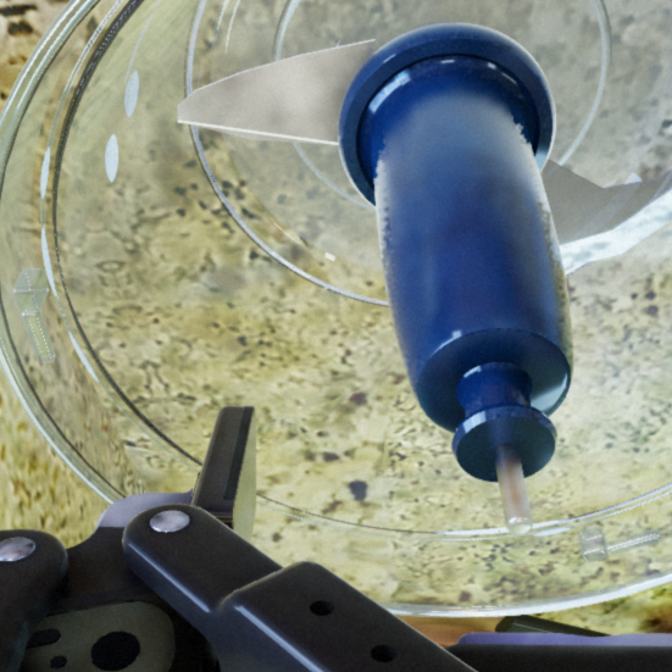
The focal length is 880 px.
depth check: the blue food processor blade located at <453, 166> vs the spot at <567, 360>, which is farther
blue food processor blade located at <453, 166>
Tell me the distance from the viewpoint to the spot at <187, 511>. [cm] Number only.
11.3
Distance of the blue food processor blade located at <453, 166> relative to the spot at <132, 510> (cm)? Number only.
12.3
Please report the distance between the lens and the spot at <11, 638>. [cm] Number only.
9.1
